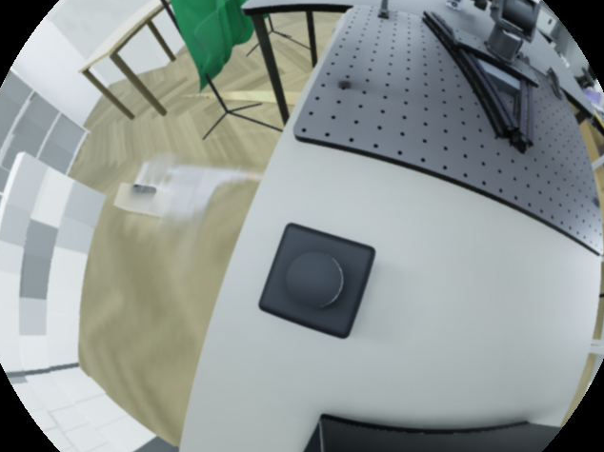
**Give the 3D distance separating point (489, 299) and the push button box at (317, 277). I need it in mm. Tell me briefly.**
Close to 223 mm.

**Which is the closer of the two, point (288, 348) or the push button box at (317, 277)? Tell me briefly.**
The push button box at (317, 277), by the look of it.

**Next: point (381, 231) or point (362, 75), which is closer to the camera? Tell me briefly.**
Pretty sure it's point (381, 231).

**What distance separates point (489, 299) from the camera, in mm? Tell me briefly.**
Maybe 196 mm.

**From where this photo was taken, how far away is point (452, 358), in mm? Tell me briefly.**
The depth is 187 mm.

